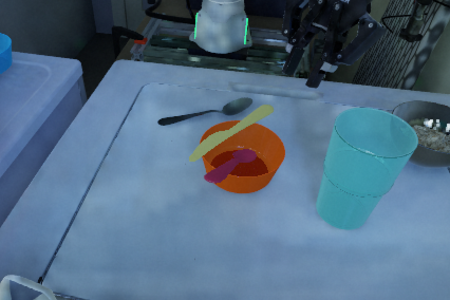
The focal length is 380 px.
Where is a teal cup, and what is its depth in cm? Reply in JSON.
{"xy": [369, 172], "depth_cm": 41.0}
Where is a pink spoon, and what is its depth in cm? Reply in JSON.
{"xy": [239, 154], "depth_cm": 58.1}
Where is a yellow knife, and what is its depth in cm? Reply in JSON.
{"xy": [237, 128], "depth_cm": 55.9}
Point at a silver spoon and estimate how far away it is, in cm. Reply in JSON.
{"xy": [239, 105], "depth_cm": 67.7}
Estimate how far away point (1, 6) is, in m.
1.825
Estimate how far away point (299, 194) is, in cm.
53.8
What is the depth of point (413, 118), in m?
0.609
